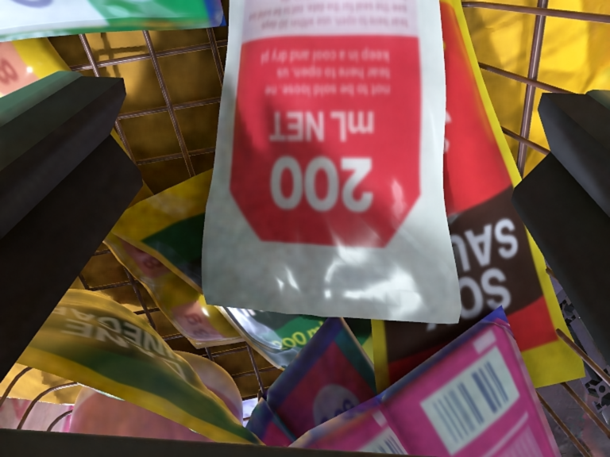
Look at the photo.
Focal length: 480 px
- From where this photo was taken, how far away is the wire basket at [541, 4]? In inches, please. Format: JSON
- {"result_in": 5.6}
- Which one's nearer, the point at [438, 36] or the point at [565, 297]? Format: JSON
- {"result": "point at [438, 36]"}
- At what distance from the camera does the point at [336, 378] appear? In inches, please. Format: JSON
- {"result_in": 7.2}
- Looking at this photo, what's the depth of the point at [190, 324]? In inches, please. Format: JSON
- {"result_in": 9.1}
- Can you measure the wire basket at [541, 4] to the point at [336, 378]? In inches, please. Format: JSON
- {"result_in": 5.6}
